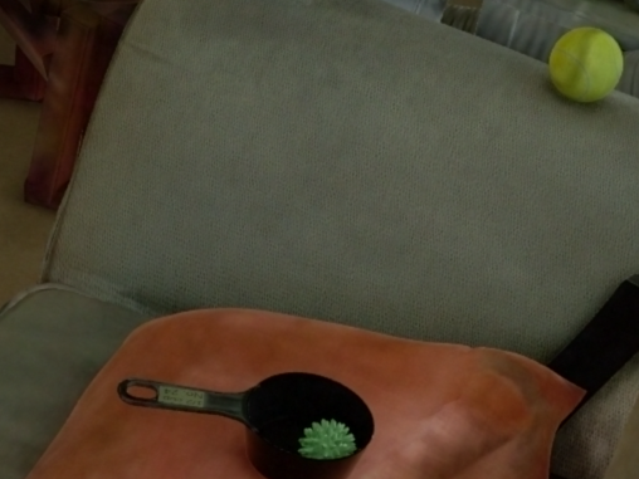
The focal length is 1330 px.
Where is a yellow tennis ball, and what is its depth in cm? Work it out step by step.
Location: (595, 53)
Opposite edges: (586, 27), (586, 101)
Size in the image = 101 − 27 = 74 px
Real size ≈ 6.3 cm
Distance from the camera = focal length × real size / size in the image = 1330 × 6.3 / 74 = 113.2 cm
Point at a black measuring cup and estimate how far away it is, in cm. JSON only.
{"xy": [279, 415], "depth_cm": 92.7}
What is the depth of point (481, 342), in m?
1.177
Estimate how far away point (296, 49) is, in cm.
118.5
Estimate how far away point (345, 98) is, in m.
1.165
